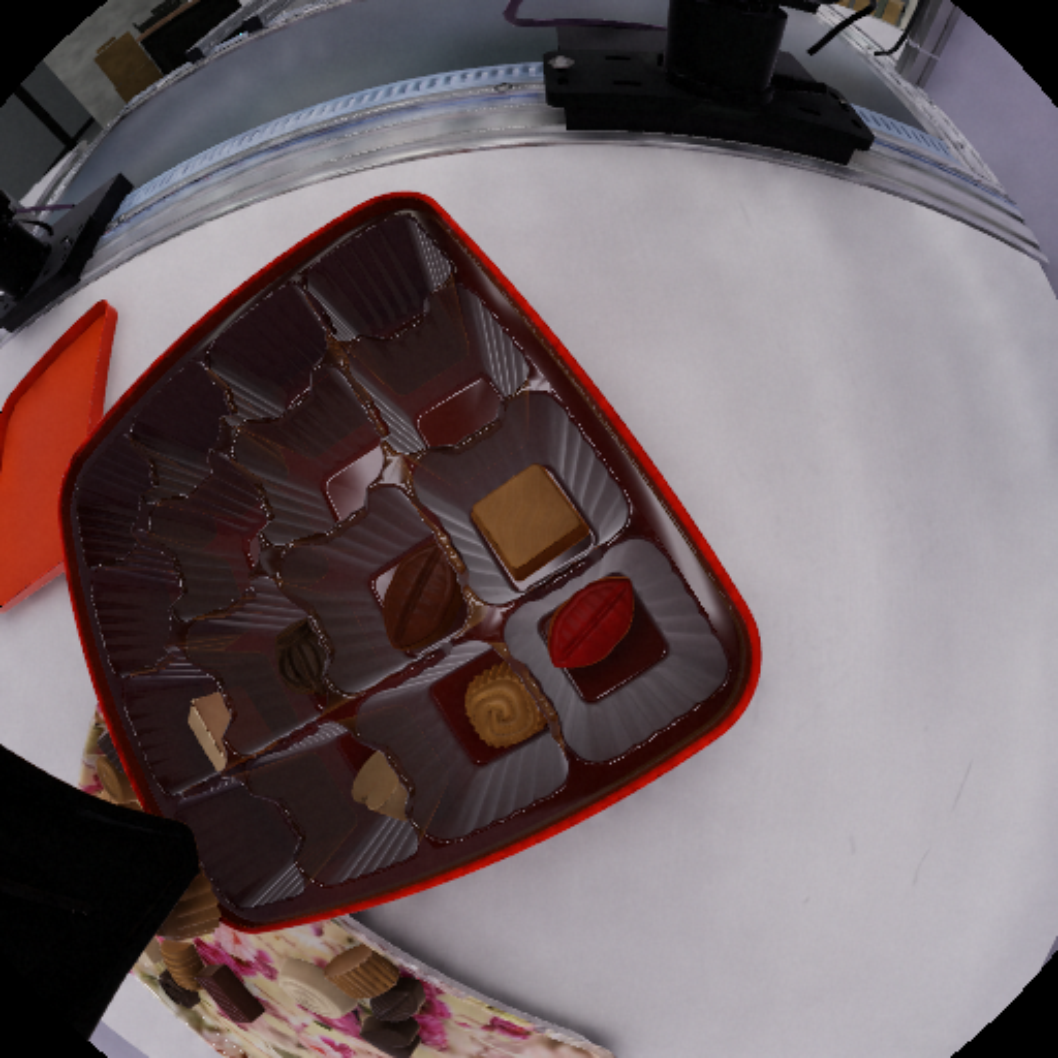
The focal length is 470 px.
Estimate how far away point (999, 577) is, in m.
0.133
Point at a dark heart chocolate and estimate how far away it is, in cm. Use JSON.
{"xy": [393, 1036], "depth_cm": 10.7}
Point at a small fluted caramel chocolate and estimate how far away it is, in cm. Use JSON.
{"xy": [344, 972], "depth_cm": 11.1}
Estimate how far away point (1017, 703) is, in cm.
12.1
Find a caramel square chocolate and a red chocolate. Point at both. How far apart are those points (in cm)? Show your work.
Caramel square chocolate: at (523, 505), depth ~ 13.9 cm
Red chocolate: at (592, 610), depth ~ 13.4 cm
Offset in the image plane ~ 3.7 cm
Depth offset = 13.9 - 13.4 = 0.5 cm
Total distance = sqrt(offset in the image plane**2 + depth offset**2) = sqrt(3.7**2 + 0.5**2) = 3.7 cm
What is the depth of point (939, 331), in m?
0.155
